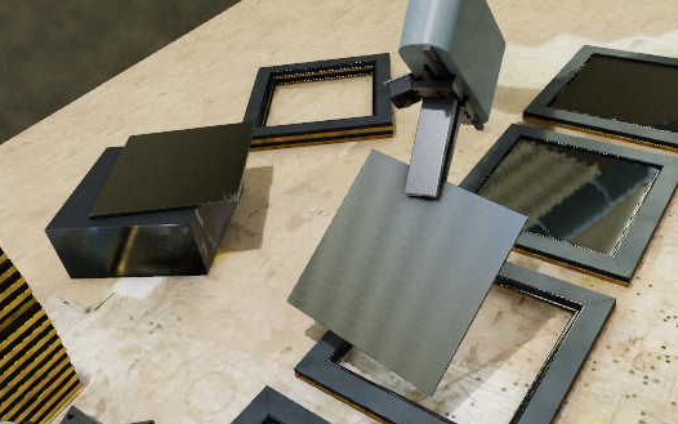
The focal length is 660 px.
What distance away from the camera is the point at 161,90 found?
1094mm

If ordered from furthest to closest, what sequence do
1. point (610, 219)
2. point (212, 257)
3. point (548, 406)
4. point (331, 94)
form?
1. point (331, 94)
2. point (212, 257)
3. point (610, 219)
4. point (548, 406)

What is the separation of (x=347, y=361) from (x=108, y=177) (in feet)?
1.168

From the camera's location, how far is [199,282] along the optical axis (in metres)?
0.710

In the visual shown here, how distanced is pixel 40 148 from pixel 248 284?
0.495 metres

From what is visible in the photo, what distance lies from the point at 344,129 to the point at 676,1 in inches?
24.62

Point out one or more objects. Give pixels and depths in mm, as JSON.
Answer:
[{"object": "square mirror", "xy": [442, 246], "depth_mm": 547}]

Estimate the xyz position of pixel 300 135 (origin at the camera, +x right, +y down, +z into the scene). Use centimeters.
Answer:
(-5.0, -10.1, 88.1)

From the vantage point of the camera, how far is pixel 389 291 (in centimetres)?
55.6

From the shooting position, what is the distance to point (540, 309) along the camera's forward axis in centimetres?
61.1

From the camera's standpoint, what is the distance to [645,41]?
0.983 metres

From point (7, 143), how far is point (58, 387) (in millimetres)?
569

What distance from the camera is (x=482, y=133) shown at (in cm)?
85.5

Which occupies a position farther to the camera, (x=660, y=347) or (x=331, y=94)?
(x=331, y=94)

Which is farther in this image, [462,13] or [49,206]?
[49,206]

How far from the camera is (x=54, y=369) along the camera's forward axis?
0.585 meters

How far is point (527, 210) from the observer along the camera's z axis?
27.84 inches

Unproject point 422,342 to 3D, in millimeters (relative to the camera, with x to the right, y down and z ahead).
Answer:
(67, 104, 530)
